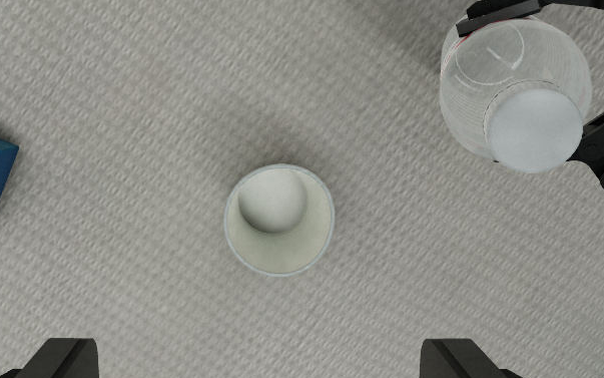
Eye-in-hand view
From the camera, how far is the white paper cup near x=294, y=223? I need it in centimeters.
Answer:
Approx. 43.8 cm
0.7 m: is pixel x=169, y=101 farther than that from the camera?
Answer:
No
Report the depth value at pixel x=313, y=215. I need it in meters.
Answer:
Approx. 0.412 m
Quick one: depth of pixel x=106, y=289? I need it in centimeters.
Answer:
Approx. 43.7 cm
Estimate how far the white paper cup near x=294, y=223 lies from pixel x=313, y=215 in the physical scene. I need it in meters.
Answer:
Approx. 0.031 m
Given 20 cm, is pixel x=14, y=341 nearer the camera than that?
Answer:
No
